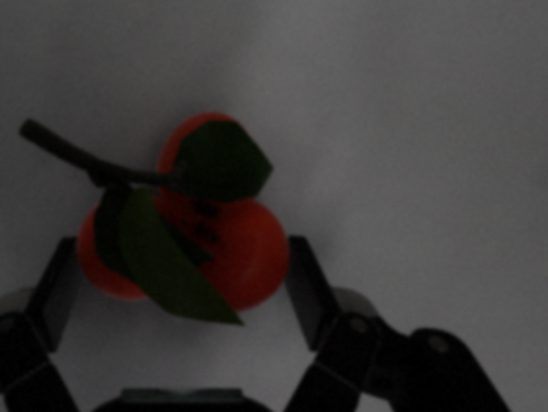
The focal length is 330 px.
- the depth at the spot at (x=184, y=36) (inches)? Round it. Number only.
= 5
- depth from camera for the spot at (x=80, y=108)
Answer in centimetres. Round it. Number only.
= 13
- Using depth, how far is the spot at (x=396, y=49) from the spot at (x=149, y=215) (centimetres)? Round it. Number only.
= 14
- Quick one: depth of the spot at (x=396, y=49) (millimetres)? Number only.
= 162
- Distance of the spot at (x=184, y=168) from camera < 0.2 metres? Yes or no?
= Yes.
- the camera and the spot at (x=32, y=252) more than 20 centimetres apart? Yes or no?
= No.
